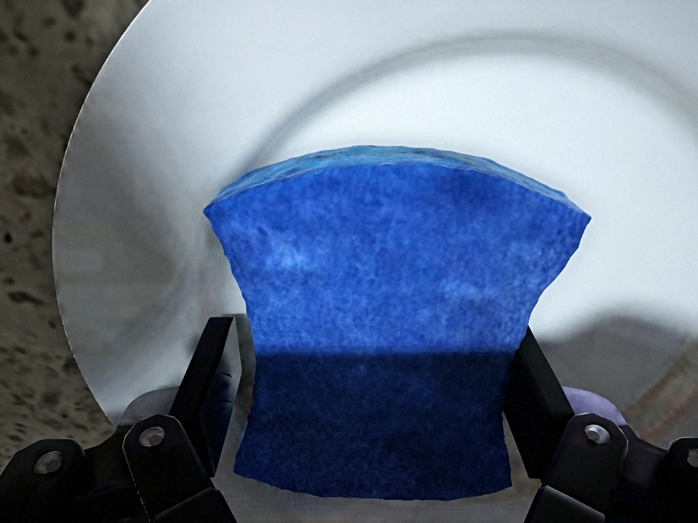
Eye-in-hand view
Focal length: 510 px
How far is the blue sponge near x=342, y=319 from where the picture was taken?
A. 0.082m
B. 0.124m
B.

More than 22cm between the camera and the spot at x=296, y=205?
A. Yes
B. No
B.

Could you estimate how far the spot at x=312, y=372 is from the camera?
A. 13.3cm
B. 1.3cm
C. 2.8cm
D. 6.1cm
A.

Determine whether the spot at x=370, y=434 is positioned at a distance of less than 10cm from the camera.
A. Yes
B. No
B.

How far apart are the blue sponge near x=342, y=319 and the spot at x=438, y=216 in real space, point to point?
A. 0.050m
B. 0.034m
B.

